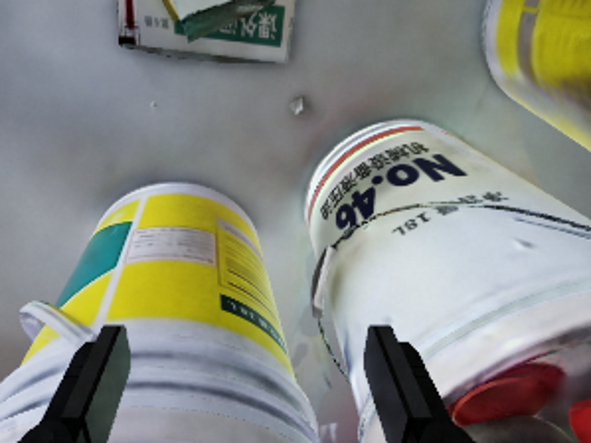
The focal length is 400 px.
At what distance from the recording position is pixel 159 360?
293 millimetres

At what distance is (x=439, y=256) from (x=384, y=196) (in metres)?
0.110

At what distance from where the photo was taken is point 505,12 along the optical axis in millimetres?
484

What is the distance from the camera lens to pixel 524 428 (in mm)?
308

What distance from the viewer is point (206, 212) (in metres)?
0.513

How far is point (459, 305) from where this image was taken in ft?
0.992

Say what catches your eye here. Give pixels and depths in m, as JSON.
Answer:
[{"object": "white bucket", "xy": [437, 234], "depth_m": 0.359}]

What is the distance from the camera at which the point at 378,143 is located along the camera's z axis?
0.521 m

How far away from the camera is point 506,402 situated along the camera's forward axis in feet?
0.997

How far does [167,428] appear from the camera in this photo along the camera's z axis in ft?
0.801

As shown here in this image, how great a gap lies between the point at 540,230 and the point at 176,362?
0.293 metres

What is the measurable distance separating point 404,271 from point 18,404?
30.9 cm

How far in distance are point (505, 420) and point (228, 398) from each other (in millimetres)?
194

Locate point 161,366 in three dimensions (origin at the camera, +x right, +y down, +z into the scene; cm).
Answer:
(-10.1, 10.0, 28.0)

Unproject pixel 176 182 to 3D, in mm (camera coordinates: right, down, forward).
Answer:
(-184, -60, 563)
